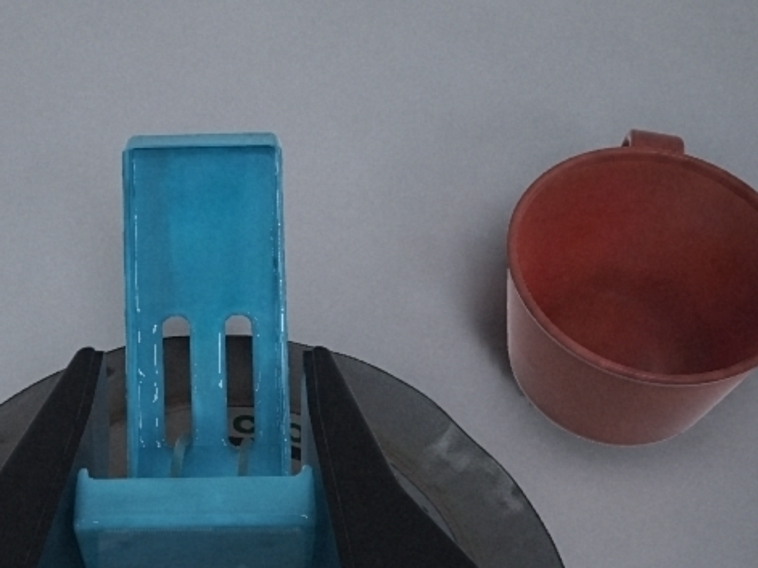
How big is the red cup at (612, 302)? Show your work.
Actual span ≈ 6.2 cm
Edge pixels: (520, 384), (748, 185)
Apparent span = √((748 - 520)² + (384 - 185)²) = 303 px
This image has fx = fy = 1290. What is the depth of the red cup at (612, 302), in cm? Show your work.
Distance = focal length · actual span / apparent span = 1290 · 6.2 / 303 = 26.4 cm
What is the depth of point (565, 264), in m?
0.292
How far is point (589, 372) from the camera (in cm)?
24.6
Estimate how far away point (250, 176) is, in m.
0.179
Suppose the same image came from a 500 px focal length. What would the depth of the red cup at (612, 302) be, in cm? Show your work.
Distance = focal length · actual span / apparent span = 500 · 6.2 / 303 = 10.2 cm
